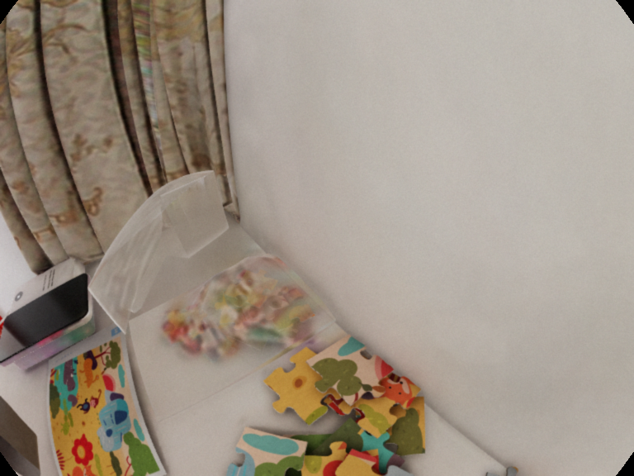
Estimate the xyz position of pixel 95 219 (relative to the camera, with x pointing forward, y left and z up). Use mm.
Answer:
(280, 314, 26)

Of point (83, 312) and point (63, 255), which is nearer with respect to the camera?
point (83, 312)

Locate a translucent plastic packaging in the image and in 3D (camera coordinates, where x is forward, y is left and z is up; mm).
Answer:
(179,224), at (272, 157, 16)

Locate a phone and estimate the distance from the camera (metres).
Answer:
(77, 310), 0.194 metres

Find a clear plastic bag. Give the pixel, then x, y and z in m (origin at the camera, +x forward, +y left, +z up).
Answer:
(259, 316), at (0.223, 0.051, -0.069)

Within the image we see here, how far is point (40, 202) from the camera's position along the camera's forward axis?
0.21 metres

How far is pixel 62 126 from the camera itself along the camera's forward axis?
0.603ft

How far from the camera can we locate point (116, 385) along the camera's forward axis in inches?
6.76

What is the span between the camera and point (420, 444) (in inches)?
5.91

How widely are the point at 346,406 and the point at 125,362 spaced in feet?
0.71

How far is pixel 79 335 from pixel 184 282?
0.507ft

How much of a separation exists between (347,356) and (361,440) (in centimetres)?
7.8

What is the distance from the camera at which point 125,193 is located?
0.995 ft

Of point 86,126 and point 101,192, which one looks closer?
point 86,126

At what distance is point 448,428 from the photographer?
159 millimetres

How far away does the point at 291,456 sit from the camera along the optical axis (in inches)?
5.58

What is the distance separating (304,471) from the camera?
0.13m

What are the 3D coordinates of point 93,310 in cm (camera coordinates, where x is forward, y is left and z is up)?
(24.3, 28.7, -9.3)

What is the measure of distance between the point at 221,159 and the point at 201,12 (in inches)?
7.67

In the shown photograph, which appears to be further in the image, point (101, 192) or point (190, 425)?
point (101, 192)
